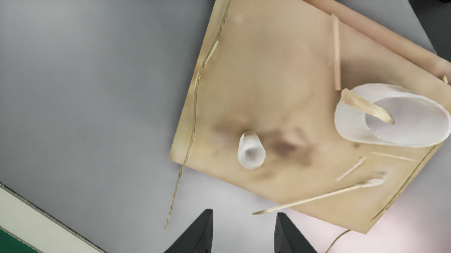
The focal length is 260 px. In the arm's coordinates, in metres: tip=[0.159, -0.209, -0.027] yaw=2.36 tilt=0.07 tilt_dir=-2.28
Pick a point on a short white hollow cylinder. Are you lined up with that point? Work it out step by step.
Short white hollow cylinder: pixel (247, 147)
Spot straight below the gripper: (247, 167)
Offset right in the image ≈ 0.000 m
Offset up in the image ≈ 0.013 m
Image right, in the arm's axes = (cos(yaw), sin(yaw)) = (cos(2.36), sin(2.36)) = (-0.710, 0.704)
Image up, in the arm's axes = (-sin(yaw), cos(yaw)) = (-0.704, -0.710)
Move = offset right × image right + offset up × image up = 0.000 × (-0.710, 0.704) + 0.013 × (-0.704, -0.710) = (-0.009, -0.009) m
Goal = tip + move = (0.159, -0.209) + (-0.009, -0.009) = (0.150, -0.218) m
Length of the move = √((-0.009)² + (-0.009)²) = 0.013 m
Lined up (within 0.02 m)? 0.013 < 0.02, so yes
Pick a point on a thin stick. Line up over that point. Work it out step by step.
Thin stick: pixel (335, 27)
Spot straight below the gripper: (247, 167)
Offset right in the image ≈ 0.046 m
Offset up in the image ≈ 0.076 m
Image right, in the arm's axes = (cos(yaw), sin(yaw)) = (cos(2.36), sin(2.36)) = (-0.710, 0.704)
Image up, in the arm's axes = (-sin(yaw), cos(yaw)) = (-0.704, -0.710)
Move = offset right × image right + offset up × image up = 0.046 × (-0.710, 0.704) + 0.076 × (-0.704, -0.710) = (-0.086, -0.022) m
Goal = tip + move = (0.159, -0.209) + (-0.086, -0.022) = (0.073, -0.231) m
Length of the move = √((-0.086)² + (-0.022)²) = 0.089 m
Already lined up (within 0.02 m)? 0.089 ≥ 0.02, so no
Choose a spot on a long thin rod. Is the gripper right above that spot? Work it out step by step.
Long thin rod: pixel (368, 184)
Spot straight below the gripper: (247, 167)
Offset right in the image ≈ 0.088 m
Offset up in the image ≈ -0.025 m
Image right, in the arm's axes = (cos(yaw), sin(yaw)) = (cos(2.36), sin(2.36)) = (-0.710, 0.704)
Image up, in the arm's axes = (-sin(yaw), cos(yaw)) = (-0.704, -0.710)
Move = offset right × image right + offset up × image up = 0.088 × (-0.710, 0.704) + (-0.025) × (-0.704, -0.710) = (-0.045, 0.080) m
Goal = tip + move = (0.159, -0.209) + (-0.045, 0.080) = (0.114, -0.129) m
Length of the move = √((-0.045)² + 0.080²) = 0.092 m
Lined up (within 0.02 m)? 0.092 ≥ 0.02, so no
